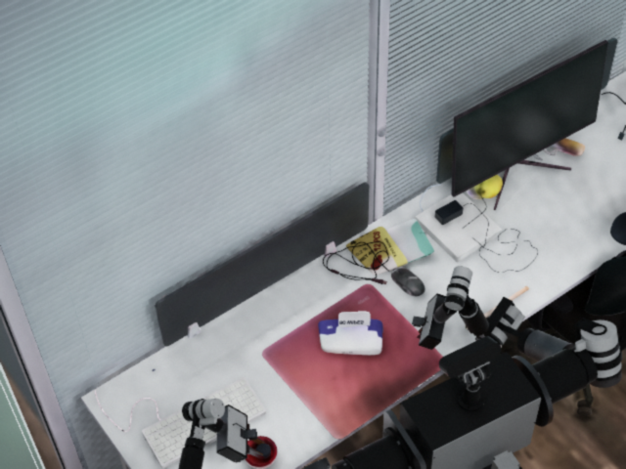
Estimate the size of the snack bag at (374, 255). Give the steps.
Actual span: about 13.1 cm
Edges: (363, 264), (394, 241)
Span in the image = sqrt((394 - 363)^2 + (264 - 241)^2) = 39 px
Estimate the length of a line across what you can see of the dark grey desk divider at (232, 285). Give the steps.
Actual span: about 80.6 cm
Edges: (159, 328), (368, 207)
Span in the image = sqrt((368 - 159)^2 + (328 - 207)^2) = 241 px
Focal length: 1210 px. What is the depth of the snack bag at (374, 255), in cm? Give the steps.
Distance = focal length * actual span / span in the image = 1210 * 13.1 / 39 = 406.4 cm
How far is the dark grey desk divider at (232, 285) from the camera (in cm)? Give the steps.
Distance = focal length * actual span / span in the image = 1210 * 80.6 / 241 = 404.7 cm
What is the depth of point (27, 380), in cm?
361.6
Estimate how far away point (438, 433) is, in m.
3.087
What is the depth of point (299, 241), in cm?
388.3
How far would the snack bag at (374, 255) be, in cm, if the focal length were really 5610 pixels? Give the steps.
Distance = focal length * actual span / span in the image = 5610 * 13.1 / 39 = 1884.4 cm
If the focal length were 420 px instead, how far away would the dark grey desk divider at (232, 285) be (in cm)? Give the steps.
Distance = focal length * actual span / span in the image = 420 * 80.6 / 241 = 140.5 cm
